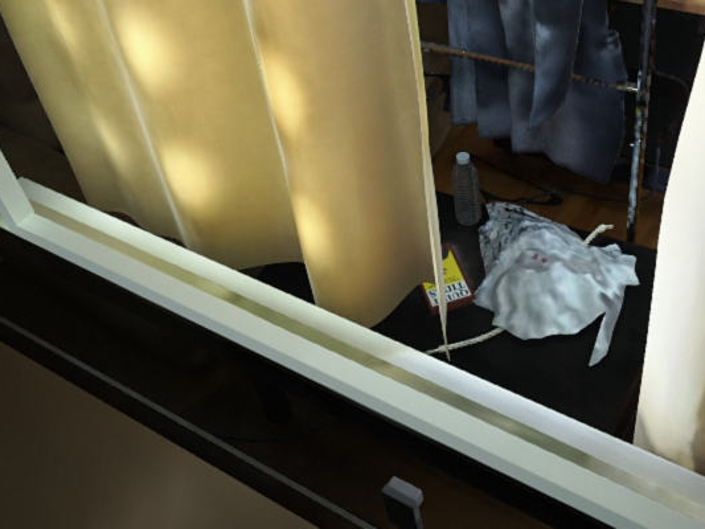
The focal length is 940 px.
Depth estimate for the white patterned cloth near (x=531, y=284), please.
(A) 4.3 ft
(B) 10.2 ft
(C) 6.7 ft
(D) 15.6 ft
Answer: C
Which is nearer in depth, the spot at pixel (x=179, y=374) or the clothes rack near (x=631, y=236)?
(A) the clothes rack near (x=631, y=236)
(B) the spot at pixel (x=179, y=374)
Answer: A
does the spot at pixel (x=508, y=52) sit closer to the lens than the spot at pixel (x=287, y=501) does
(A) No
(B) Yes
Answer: B
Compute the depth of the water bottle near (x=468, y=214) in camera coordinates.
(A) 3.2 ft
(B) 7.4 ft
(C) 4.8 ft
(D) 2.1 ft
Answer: B
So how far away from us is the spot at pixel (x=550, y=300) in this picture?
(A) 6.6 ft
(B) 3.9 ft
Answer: A
